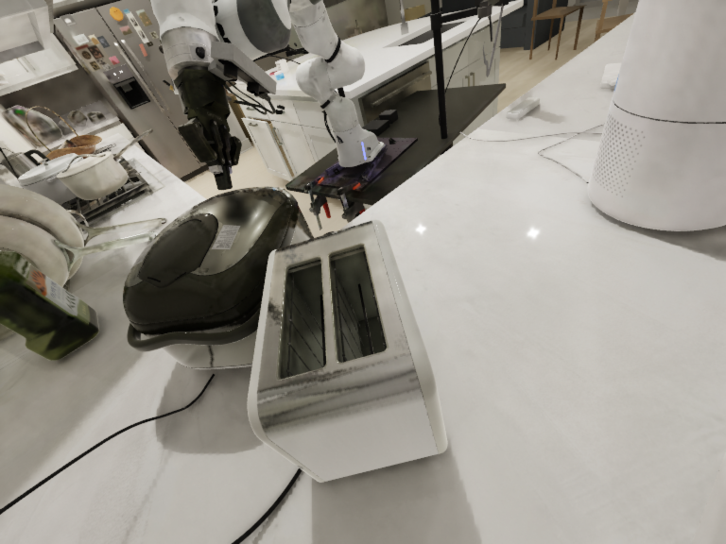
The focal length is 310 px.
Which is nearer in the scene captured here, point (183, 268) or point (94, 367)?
point (183, 268)

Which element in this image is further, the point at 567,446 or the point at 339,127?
the point at 339,127

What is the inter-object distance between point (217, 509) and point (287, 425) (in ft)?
0.789

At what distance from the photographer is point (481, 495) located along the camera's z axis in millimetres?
318

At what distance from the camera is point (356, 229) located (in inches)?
14.72

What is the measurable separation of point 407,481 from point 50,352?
2.422 feet

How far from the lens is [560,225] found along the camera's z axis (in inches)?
22.05

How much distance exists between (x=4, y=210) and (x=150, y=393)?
61.9 cm

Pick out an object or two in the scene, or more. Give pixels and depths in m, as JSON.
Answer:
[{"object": "green oil bottle", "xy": [34, 314], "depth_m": 0.584}, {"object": "cream pot lid", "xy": [70, 169], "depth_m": 1.181}]

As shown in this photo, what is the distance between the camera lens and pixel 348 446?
10.97 inches

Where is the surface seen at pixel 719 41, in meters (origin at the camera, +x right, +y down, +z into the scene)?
(0.385, -0.250, 0.332)

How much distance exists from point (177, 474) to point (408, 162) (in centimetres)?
123.0

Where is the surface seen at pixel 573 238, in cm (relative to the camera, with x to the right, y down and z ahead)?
(36.3, -5.8, 53.0)

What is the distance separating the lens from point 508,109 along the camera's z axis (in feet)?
3.178

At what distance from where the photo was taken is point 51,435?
0.511 m

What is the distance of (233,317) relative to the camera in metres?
0.390

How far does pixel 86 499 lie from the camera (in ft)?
1.377

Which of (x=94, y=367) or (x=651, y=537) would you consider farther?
(x=94, y=367)
